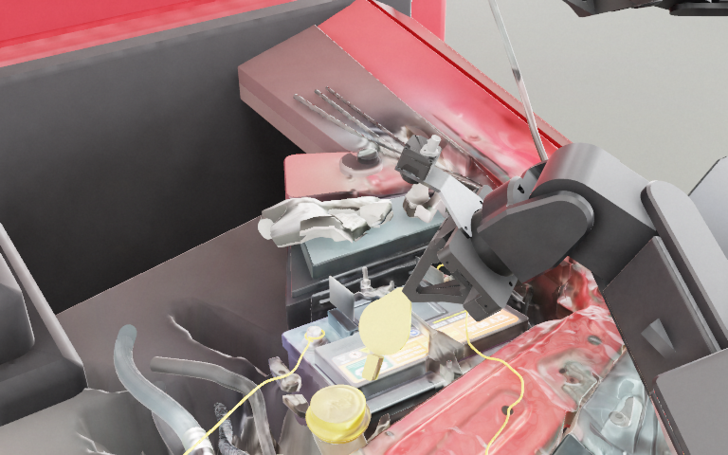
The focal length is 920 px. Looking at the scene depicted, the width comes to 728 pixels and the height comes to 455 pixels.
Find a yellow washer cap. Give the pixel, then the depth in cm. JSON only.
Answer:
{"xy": [390, 324], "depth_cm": 87.6}

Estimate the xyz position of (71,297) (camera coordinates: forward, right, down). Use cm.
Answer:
(158.7, -50.6, 12.1)

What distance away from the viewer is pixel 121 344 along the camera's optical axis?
3.475 ft

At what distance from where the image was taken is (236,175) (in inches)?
65.38

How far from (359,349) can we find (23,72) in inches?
28.96

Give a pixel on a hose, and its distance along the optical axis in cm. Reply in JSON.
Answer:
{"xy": [162, 405], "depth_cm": 95.2}

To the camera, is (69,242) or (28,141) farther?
(69,242)

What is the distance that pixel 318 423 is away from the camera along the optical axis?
0.82 meters

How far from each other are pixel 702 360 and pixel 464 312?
0.51 m

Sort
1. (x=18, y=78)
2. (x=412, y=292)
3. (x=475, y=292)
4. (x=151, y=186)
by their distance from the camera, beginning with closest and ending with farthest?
(x=475, y=292) < (x=412, y=292) < (x=18, y=78) < (x=151, y=186)

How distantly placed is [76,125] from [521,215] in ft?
3.23

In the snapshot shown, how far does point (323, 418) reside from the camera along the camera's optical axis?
820 mm

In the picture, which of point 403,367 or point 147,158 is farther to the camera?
point 147,158

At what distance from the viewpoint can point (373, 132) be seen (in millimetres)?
1307

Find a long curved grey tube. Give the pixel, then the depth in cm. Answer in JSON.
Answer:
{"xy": [201, 372], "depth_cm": 101.0}

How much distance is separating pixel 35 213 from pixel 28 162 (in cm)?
9.2

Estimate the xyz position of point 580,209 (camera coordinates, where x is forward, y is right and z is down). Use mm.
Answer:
(631, 149, -12)

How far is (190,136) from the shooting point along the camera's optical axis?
1.57 metres

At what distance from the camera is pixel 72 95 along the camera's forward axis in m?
1.42

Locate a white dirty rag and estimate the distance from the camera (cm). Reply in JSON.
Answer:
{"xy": [371, 211], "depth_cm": 110.4}

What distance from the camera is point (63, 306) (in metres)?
1.59

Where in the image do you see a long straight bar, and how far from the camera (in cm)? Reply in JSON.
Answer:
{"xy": [535, 129], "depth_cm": 106.0}
